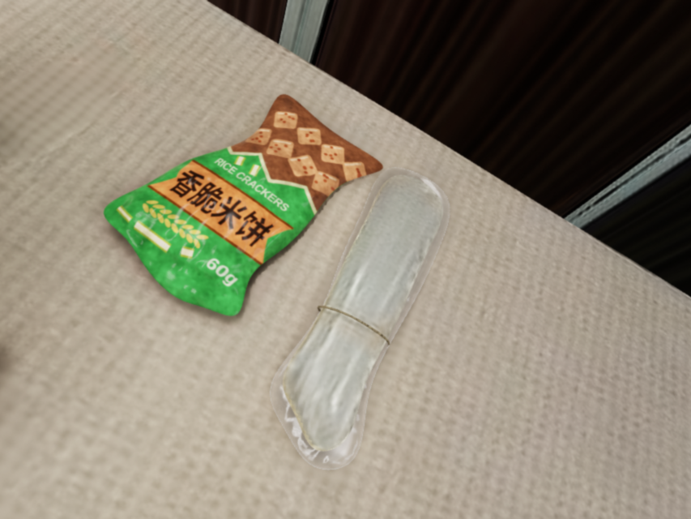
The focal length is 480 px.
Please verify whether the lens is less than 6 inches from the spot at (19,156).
No.
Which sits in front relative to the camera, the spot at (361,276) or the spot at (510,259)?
spot at (361,276)
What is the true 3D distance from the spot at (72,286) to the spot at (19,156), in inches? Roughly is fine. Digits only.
4
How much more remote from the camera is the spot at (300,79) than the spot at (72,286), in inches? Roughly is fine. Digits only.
5
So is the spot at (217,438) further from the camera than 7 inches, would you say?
Yes.
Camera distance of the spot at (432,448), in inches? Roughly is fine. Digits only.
13
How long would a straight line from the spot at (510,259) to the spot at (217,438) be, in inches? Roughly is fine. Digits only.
11
